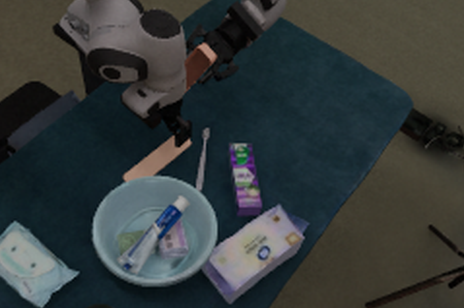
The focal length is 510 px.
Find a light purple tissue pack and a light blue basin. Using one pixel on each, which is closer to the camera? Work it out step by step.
Light purple tissue pack: at (228, 264), depth ≈ 105.9 cm
Light blue basin: at (138, 202), depth ≈ 116.7 cm
Depths: 105.9 < 116.7
Closer to the camera: light purple tissue pack
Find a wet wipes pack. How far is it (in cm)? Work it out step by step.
Pixel: (33, 268)
Edges: (9, 284), (42, 246)
Size in the image = √((42 − 9)² + (284 − 246)²) = 50 px
Real size ≈ 9.7 cm
Distance = focal length × real size / size in the image = 510 × 9.7 / 50 = 98.9 cm
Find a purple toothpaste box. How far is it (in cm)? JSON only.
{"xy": [245, 163], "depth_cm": 124.5}
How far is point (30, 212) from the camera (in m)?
1.145
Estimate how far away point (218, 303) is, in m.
1.098
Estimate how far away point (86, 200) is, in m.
1.179
